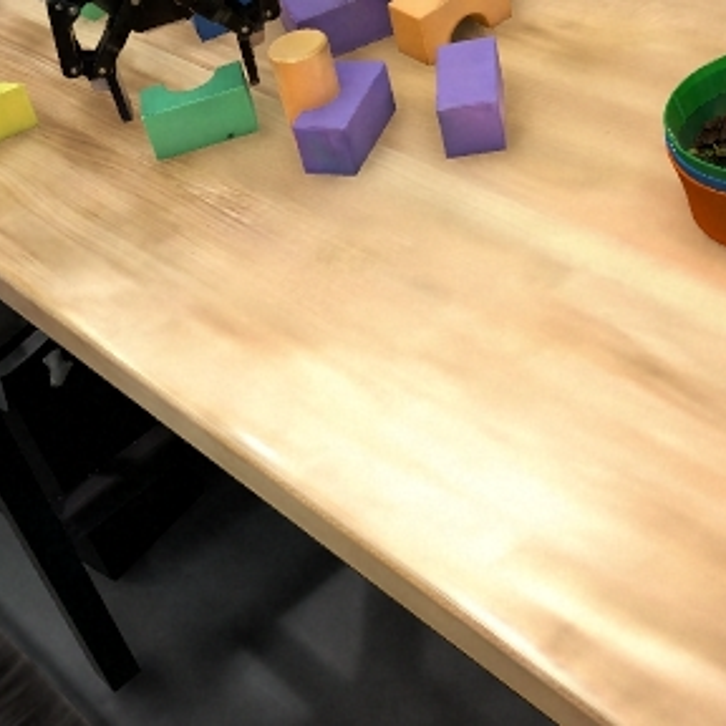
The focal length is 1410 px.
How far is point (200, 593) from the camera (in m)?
2.002
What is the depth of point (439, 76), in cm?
90.1
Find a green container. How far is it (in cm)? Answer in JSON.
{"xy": [689, 102], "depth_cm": 77.9}
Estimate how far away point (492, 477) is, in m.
0.695
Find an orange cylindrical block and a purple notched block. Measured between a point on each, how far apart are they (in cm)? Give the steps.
Orange cylindrical block: pixel (316, 86), depth ≈ 90.7 cm
Purple notched block: pixel (344, 124), depth ≈ 89.2 cm
Gap in the image plane ≈ 3.1 cm
Depth gap = 90.7 − 89.2 = 1.5 cm
Distance = √(gap in the image plane² + depth gap²) = √(3.1² + 1.5²) = 3.4 cm
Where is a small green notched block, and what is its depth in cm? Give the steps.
Location: (182, 134)
Edge pixels: (146, 126), (251, 95)
Size in pixels = √((251 − 146)² + (126 − 95)²) = 109 px
True size ≈ 7.6 cm
Distance from the camera = focal length × true size ÷ size in pixels = 1410 × 7.6 ÷ 109 = 98.3 cm
